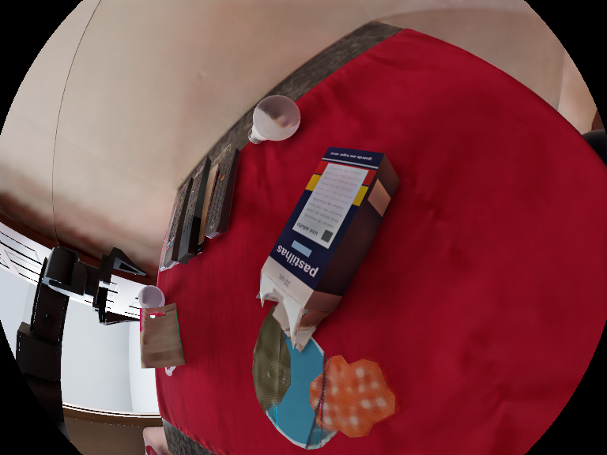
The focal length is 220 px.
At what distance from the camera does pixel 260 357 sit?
0.565 feet

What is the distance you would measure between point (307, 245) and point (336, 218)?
0.082ft

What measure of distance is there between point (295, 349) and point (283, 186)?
16.6 cm

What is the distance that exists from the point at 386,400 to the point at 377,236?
0.11 m

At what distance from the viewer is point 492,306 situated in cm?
8.3

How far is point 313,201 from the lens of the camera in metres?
0.15

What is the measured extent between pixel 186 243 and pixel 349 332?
0.895 ft

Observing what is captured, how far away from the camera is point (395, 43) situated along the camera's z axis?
0.691 feet

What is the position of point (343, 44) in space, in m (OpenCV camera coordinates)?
(0.074, -0.341, 0.303)

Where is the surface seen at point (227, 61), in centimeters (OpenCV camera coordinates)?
(-14.9, -32.4, 32.1)

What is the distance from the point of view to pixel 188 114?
397 millimetres

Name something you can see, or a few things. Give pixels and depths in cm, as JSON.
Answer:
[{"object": "short black remote", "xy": [222, 210], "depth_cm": 27.8}, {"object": "white light bulb", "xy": [282, 113], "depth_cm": 22.6}]

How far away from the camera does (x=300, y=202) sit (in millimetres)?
157

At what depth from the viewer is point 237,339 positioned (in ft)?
0.65

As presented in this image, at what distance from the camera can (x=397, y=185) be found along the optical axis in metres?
0.15

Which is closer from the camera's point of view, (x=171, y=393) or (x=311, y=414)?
(x=311, y=414)

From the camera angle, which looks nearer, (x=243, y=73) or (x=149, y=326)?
(x=149, y=326)

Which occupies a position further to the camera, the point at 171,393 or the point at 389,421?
the point at 171,393
